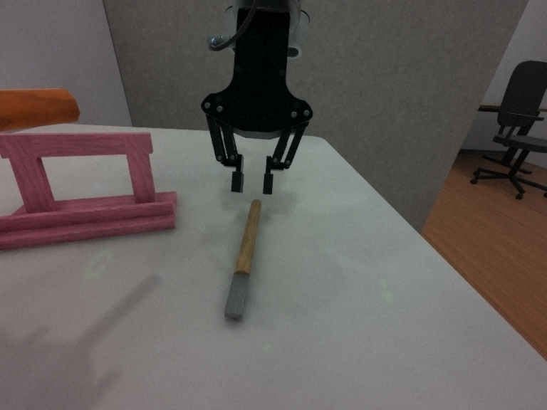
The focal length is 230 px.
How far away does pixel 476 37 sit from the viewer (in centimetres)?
77.1

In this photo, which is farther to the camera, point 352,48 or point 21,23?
point 352,48

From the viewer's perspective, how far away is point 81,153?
0.598 ft

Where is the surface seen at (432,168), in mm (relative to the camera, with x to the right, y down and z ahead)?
(695, -160, 1001)

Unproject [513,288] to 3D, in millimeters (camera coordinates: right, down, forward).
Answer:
(1210, 421, 1154)

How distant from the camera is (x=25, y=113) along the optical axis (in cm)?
6.5

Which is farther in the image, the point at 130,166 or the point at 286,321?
the point at 130,166

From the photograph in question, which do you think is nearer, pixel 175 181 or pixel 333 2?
pixel 175 181

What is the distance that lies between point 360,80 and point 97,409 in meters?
0.973

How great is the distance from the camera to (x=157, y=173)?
29.8 centimetres

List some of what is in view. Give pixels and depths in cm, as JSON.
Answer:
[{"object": "rack", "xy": [70, 218], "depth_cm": 17.6}, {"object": "orange container", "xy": [38, 112], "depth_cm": 6.7}]

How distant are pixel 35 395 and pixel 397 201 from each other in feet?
3.923

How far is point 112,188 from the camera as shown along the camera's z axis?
253 mm

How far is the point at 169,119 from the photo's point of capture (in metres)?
0.848

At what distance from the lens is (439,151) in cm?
96.5

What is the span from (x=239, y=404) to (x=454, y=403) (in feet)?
0.306

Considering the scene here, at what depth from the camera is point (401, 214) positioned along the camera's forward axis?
111.5cm

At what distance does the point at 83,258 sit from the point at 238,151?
28.2cm
